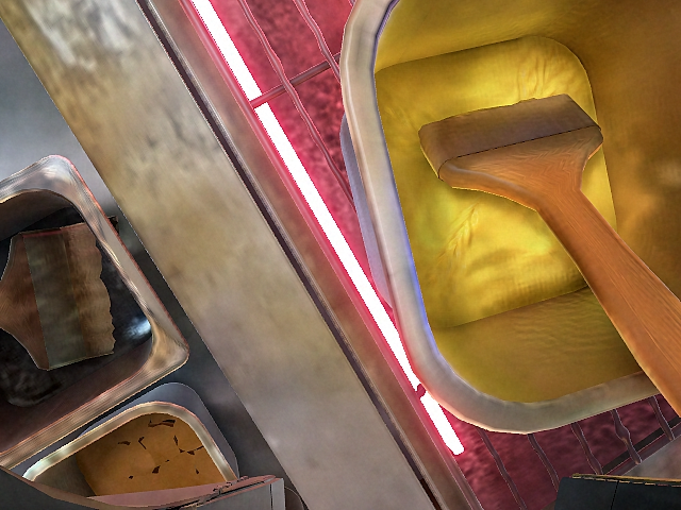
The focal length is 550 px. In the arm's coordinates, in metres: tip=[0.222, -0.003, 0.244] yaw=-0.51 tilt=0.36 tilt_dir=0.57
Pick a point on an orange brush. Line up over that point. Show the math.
Orange brush: at (542, 147)
Where the gripper would land: (302, 301)
Gap right in the image ≈ 0.081 m
Gap up in the image ≈ 0.067 m
Image right, in the arm's axes = (cos(yaw), sin(yaw)) = (cos(-0.51), sin(-0.51)) = (0.873, -0.488)
Image up, in the arm's axes = (-sin(yaw), cos(yaw)) = (0.488, 0.873)
Move = gap right * image right + gap up * image up = 0.081 * (0.873, -0.488) + 0.067 * (0.488, 0.873) = (0.103, 0.019) m
Goal = tip + move = (0.222, -0.003) + (0.103, 0.019) = (0.325, 0.016) m
Length of the move = sqrt(0.103^2 + 0.019^2) = 0.105 m
Lined up before the move (within 0.02 m)? 0.105 >= 0.02, so no
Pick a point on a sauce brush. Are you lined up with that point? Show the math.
Sauce brush: at (62, 324)
Where the gripper would land: (302, 301)
Gap right in the image ≈ -0.161 m
Gap up in the image ≈ -0.036 m
Image right, in the arm's axes = (cos(yaw), sin(yaw)) = (cos(-0.51), sin(-0.51)) = (0.873, -0.488)
Image up, in the arm's axes = (-sin(yaw), cos(yaw)) = (0.488, 0.873)
Move = gap right * image right + gap up * image up = -0.161 * (0.873, -0.488) + (-0.036) * (0.488, 0.873) = (-0.158, 0.047) m
Goal = tip + move = (0.222, -0.003) + (-0.158, 0.047) = (0.064, 0.044) m
Length of the move = sqrt((-0.158)^2 + 0.047^2) = 0.165 m
Lined up (within 0.02 m)? 0.165 >= 0.02, so no
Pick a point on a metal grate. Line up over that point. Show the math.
Metal grate: at (284, 87)
Where the gripper would land: (302, 301)
Gap right in the image ≈ -0.009 m
Gap up in the image ≈ 0.098 m
Image right, in the arm's axes = (cos(yaw), sin(yaw)) = (cos(-0.51), sin(-0.51)) = (0.873, -0.488)
Image up, in the arm's axes = (-sin(yaw), cos(yaw)) = (0.488, 0.873)
Move = gap right * image right + gap up * image up = -0.009 * (0.873, -0.488) + 0.098 * (0.488, 0.873) = (0.040, 0.090) m
Goal = tip + move = (0.222, -0.003) + (0.040, 0.090) = (0.262, 0.087) m
Length of the move = sqrt(0.040^2 + 0.090^2) = 0.098 m
Lined up before the move (within 0.02 m)? 0.098 >= 0.02, so no
